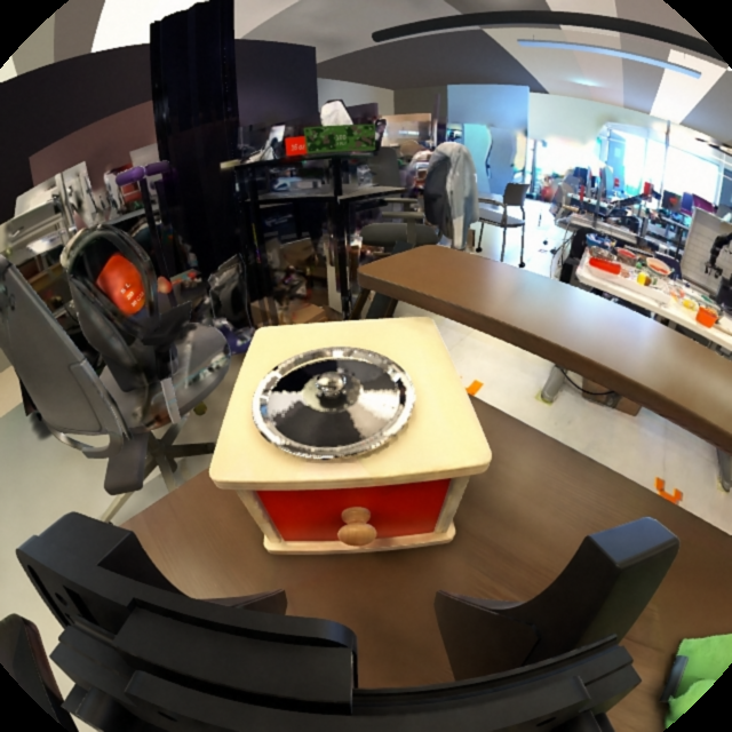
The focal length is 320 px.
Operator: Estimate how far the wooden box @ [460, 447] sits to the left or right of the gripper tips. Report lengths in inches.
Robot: That's 2.1 in right.
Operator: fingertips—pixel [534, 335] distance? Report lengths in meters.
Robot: 0.202 m from the fingertips.
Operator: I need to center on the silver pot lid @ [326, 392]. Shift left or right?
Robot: I'm going with left.
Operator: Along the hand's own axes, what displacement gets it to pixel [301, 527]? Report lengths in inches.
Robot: Move 1.6 in left, 0.6 in down and 3.0 in forward.
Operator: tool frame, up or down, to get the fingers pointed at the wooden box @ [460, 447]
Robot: Move up.
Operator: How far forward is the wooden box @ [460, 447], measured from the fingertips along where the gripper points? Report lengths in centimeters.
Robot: 4.7 cm in the pointing direction.
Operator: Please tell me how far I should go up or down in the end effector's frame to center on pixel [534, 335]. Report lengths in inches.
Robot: The TCP, moving up or down in the end effector's frame to center on pixel [534, 335], needs to go 4.5 in up.
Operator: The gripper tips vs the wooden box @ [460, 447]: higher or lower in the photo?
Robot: In the photo, the gripper tips appear lower than the wooden box @ [460, 447].
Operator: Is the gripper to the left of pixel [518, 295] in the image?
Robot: yep
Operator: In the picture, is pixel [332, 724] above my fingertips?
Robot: Nope.
